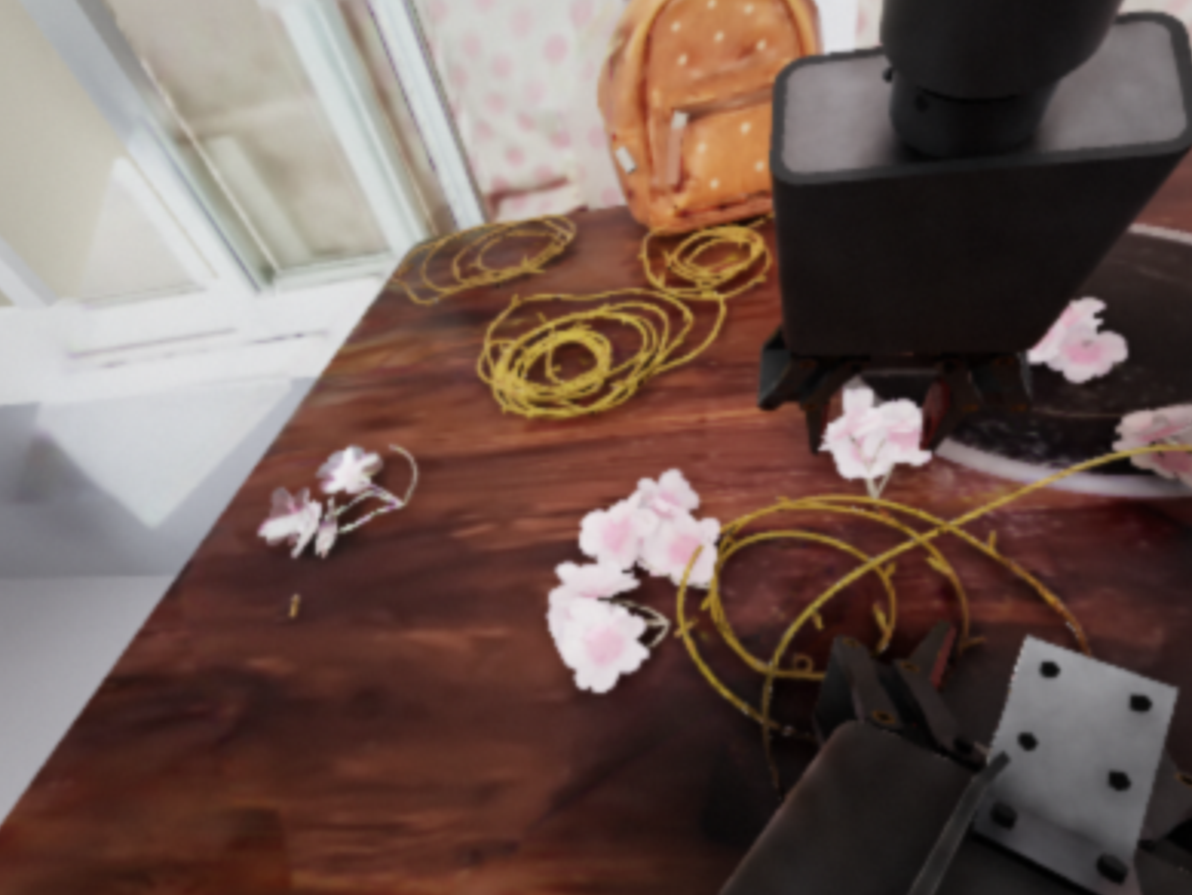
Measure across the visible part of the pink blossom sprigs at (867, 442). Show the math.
Physical size ≈ 5.3 cm
Endpoints: (839, 467), (912, 403)
Size in pixels = √((912 - 839)² + (467 - 403)²) = 97 px
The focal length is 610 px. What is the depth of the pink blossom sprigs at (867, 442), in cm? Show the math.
Depth = focal length × physical size / size in pixels = 610 × 5.3 / 97 = 33.3 cm
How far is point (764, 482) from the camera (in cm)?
37.1
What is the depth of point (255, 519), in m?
0.43
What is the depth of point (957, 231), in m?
0.17
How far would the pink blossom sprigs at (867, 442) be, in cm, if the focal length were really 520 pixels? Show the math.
Depth = focal length × physical size / size in pixels = 520 × 5.3 / 97 = 28.4 cm
